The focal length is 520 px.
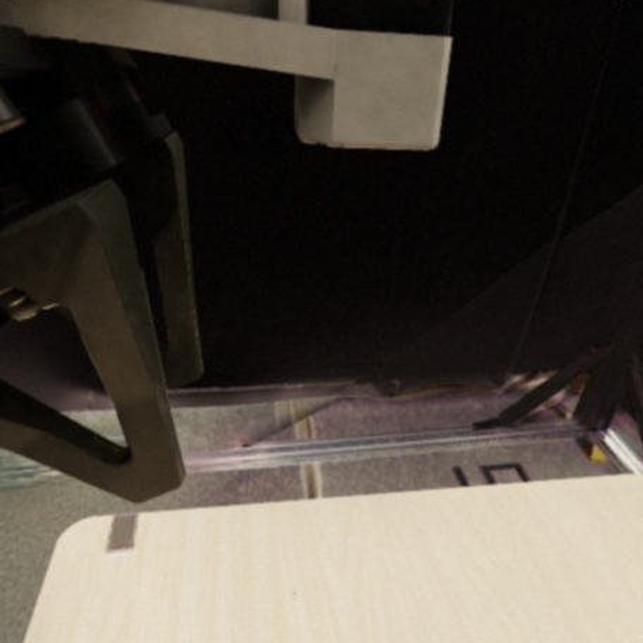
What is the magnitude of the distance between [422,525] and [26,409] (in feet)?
1.41

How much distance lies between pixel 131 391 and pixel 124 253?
3.2 cm

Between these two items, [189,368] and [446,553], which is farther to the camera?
[446,553]

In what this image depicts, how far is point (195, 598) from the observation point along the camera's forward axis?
15.90 inches

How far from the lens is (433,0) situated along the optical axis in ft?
0.34

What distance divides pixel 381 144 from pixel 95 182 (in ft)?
0.29

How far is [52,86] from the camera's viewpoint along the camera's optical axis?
0.10m

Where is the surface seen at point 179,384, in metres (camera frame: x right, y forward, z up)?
(-0.050, 0.184, -0.023)

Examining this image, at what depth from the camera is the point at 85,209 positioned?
0.09 m

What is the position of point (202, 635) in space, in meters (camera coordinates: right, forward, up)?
(-0.090, 0.379, -0.237)

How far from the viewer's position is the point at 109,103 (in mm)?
116

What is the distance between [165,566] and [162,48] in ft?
1.40

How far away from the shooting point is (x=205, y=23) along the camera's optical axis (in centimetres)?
9.9

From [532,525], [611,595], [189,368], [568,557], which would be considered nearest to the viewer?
[189,368]

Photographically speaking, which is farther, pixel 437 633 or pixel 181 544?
pixel 181 544

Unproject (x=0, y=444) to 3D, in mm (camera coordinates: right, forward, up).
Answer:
(-72, 118, -28)

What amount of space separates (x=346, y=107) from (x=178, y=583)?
16.45 inches

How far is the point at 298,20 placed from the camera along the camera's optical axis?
0.337ft

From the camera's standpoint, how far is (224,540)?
45.1cm

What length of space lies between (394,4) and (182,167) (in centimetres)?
8.8

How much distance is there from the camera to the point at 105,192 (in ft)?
0.31

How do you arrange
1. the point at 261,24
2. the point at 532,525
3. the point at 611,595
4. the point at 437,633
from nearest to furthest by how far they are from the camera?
the point at 261,24, the point at 437,633, the point at 611,595, the point at 532,525
